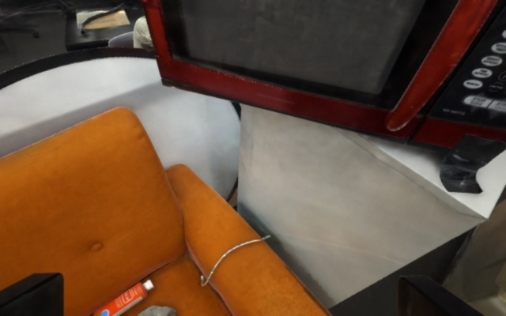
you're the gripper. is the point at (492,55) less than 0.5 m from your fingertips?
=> yes
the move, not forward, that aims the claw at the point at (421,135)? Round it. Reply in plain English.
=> I'd say 0.22 m right and 0.07 m up.
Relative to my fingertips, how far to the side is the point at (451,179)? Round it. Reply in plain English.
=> From here, 0.27 m right.
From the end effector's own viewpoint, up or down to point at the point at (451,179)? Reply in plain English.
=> Up, in its own frame.
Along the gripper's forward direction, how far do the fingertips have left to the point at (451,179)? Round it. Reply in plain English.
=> About 0.26 m along the axis.
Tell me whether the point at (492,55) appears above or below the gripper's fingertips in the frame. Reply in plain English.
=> In the frame, the point at (492,55) is above the gripper's fingertips.
